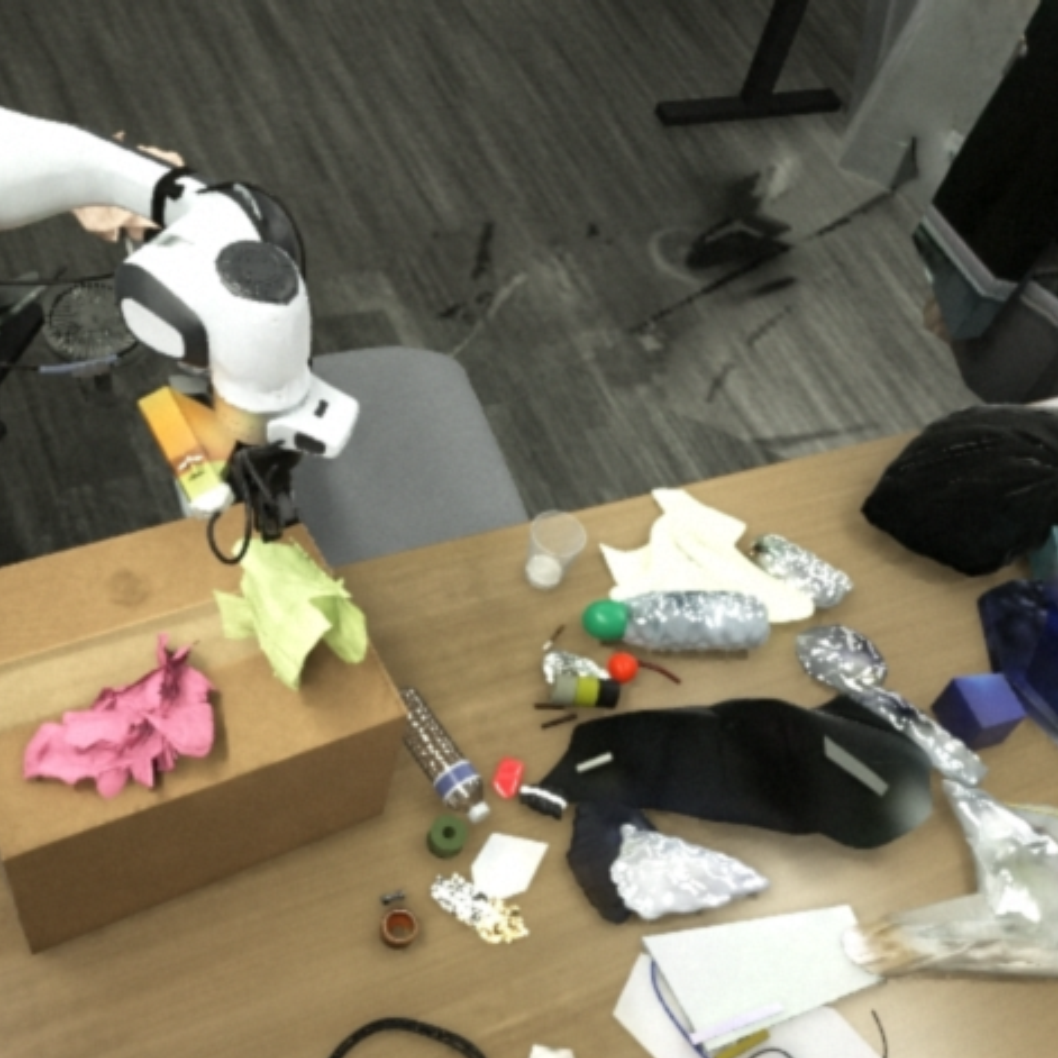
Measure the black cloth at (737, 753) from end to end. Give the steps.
Actual span: about 52.6 cm
Endpoints: (573, 728), (929, 784)
Span in the image = sqrt((929 - 573)^2 + (784 - 728)^2) = 360 px
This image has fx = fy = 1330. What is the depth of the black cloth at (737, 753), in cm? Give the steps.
Distance from the camera = focal length * actual span / span in the image = 1330 * 52.6 / 360 = 194.3 cm
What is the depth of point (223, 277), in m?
1.106
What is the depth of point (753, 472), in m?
2.312
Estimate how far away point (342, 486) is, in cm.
227.5
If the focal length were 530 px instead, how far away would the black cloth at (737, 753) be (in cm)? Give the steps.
Distance from the camera = focal length * actual span / span in the image = 530 * 52.6 / 360 = 77.4 cm
